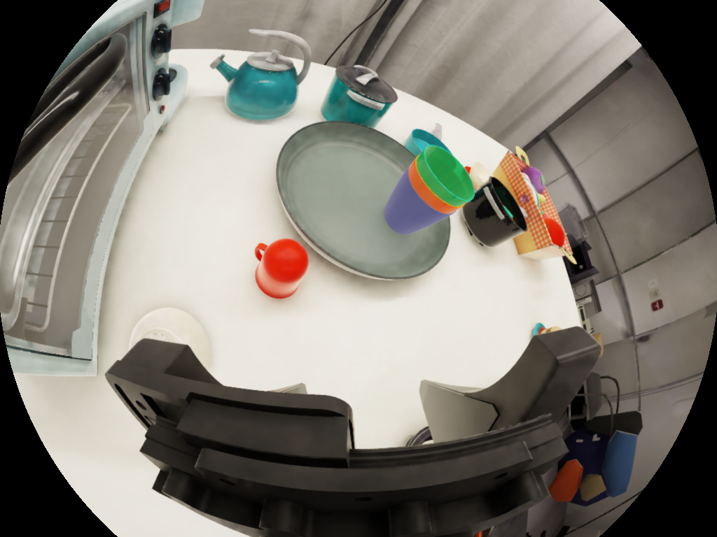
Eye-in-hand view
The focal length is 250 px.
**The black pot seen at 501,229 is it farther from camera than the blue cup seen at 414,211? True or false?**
True.

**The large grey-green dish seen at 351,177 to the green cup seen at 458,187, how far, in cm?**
It comes to 14.5 cm.

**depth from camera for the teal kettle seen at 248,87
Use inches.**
That's 10.0 in.

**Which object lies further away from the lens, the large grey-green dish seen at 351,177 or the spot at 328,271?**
That would be the large grey-green dish seen at 351,177.

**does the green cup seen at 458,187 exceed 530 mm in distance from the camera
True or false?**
False.

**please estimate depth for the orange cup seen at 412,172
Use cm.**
The orange cup seen at 412,172 sits about 24.9 cm away.

